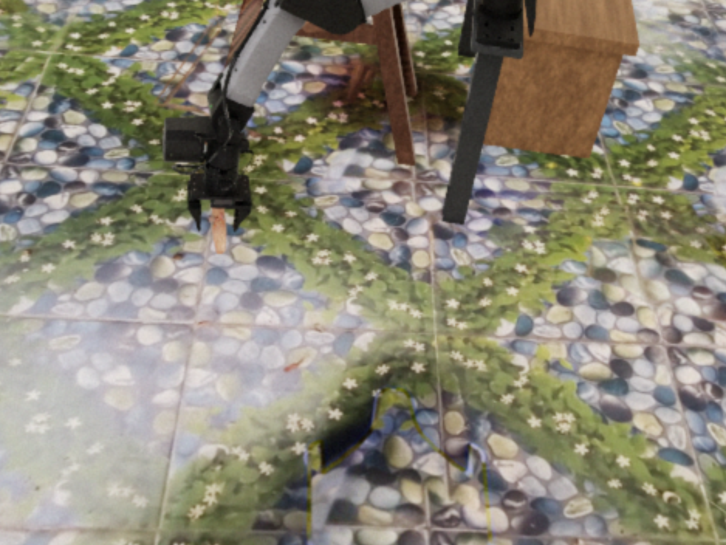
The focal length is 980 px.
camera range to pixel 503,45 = 151cm.
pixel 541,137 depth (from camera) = 202cm.
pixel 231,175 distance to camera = 167cm.
